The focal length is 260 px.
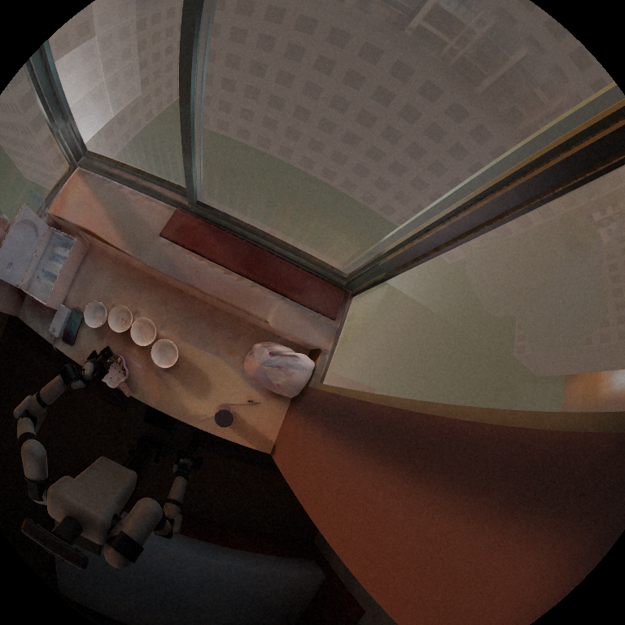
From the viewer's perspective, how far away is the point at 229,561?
1075 mm

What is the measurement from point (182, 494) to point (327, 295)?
1044 mm

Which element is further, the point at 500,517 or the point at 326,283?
the point at 326,283

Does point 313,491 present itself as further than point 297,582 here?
No

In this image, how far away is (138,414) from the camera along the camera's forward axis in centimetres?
131.6

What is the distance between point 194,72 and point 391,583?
3.499 ft

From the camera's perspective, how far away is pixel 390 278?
871 millimetres

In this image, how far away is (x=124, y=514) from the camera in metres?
1.02

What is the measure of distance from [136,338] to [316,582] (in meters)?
2.02

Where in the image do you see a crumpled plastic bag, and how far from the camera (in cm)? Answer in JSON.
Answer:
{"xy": [296, 373], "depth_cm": 100.4}

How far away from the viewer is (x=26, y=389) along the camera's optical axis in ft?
3.64

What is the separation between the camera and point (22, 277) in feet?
2.14

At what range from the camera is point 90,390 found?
4.462 feet

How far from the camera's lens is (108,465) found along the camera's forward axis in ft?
2.06

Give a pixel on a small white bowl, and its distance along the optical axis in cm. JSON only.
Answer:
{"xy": [140, 332], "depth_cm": 95.8}

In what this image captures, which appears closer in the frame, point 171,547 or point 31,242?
point 31,242

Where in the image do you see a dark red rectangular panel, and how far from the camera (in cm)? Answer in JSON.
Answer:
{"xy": [308, 292], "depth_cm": 106.0}

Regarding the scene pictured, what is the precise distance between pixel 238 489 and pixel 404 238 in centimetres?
195.3

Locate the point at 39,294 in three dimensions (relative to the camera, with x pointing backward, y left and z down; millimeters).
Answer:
(-735, 1257, -84)

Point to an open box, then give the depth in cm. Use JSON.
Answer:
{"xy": [26, 238], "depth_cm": 61.7}

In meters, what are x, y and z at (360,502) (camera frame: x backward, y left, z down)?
(-0.433, -0.097, 0.389)
